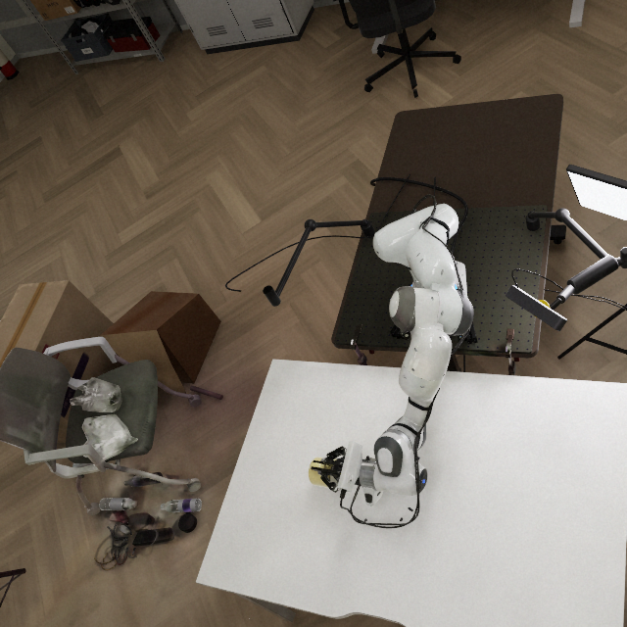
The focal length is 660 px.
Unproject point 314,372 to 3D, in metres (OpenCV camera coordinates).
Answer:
(0.005, 0.210, 2.323)

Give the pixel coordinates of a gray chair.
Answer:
[32, 382]

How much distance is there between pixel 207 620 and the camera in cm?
270.3

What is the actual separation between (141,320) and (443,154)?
1.636m

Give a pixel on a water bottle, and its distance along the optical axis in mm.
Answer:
[190, 506], 2977 mm

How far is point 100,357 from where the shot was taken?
346.8 cm

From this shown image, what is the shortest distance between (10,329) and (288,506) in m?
1.890

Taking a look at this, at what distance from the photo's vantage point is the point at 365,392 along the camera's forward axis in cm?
220.3

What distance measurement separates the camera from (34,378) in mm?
2893

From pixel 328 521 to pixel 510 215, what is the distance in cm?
122.3

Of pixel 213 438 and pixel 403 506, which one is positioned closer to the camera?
pixel 403 506

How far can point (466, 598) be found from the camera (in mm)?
1736

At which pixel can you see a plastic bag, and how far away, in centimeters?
(112, 431), 285.7 centimeters

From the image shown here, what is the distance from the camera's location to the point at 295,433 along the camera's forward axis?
87.01 inches

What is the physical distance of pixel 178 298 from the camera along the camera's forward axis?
3.432 metres

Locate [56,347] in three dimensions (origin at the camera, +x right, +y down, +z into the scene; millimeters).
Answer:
(-1173, 154, 2996)

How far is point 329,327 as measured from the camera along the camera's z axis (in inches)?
132.24

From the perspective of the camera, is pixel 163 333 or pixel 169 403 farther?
pixel 169 403

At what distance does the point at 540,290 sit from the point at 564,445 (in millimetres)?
516

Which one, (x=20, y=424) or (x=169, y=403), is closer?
(x=20, y=424)

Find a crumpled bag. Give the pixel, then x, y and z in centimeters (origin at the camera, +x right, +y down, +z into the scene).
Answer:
(108,396), at (-90.9, 36.7, 290.9)
